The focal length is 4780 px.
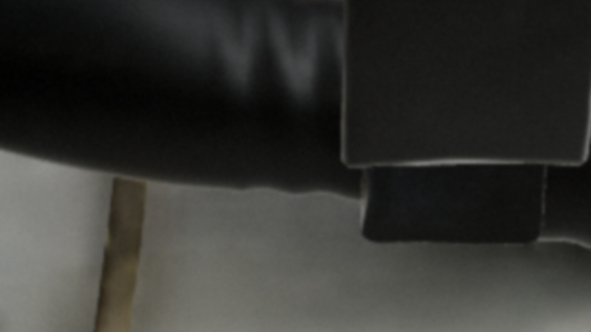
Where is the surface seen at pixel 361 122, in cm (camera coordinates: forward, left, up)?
(51.5, -0.7, 0.5)

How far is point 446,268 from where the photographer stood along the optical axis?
0.620 metres

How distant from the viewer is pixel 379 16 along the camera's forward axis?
0.494 m

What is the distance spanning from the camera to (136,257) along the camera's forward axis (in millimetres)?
613

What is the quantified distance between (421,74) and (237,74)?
0.086 m

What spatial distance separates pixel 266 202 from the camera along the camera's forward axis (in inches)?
24.65

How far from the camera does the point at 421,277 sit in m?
0.619

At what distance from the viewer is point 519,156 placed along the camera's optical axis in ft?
1.716

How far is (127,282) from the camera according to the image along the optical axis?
0.611 m

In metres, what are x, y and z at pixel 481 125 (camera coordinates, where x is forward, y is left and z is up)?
(0.517, -0.020, 0.004)

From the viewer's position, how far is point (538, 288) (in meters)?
0.618

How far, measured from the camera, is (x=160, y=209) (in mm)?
625

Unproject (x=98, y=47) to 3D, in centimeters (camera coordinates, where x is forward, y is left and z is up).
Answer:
(58.4, 2.4, 1.4)
